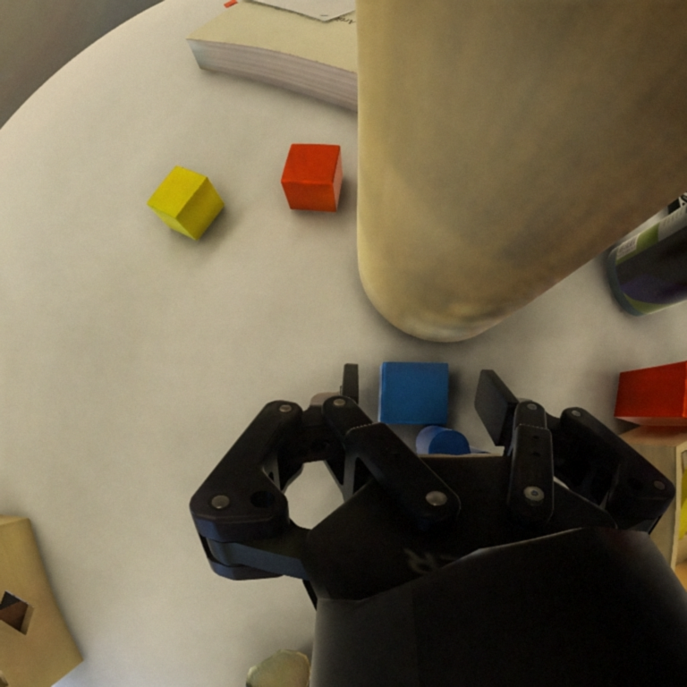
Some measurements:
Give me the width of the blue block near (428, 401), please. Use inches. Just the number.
1.3
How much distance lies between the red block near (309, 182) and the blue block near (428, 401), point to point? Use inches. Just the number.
5.0
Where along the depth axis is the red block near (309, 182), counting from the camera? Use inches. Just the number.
6.7
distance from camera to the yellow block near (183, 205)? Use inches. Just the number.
6.8
